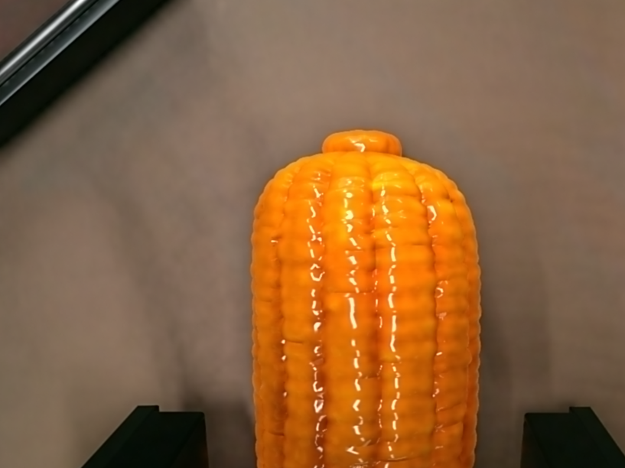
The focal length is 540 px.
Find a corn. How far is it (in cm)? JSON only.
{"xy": [379, 411], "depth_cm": 9.1}
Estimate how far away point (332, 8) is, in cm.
13.8
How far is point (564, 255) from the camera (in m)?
0.138
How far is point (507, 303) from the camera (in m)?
0.138
